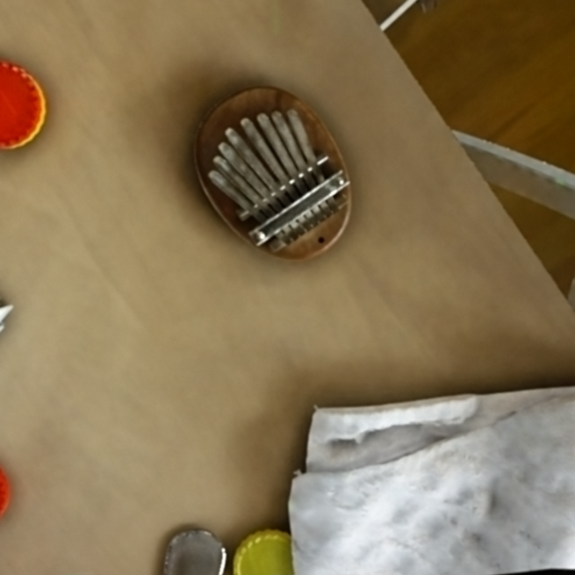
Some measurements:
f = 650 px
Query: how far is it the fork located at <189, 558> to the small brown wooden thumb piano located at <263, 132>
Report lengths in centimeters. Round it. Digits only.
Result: 18
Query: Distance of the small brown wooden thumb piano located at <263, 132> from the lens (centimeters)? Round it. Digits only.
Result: 25
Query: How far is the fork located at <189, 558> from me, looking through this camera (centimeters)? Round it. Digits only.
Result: 27
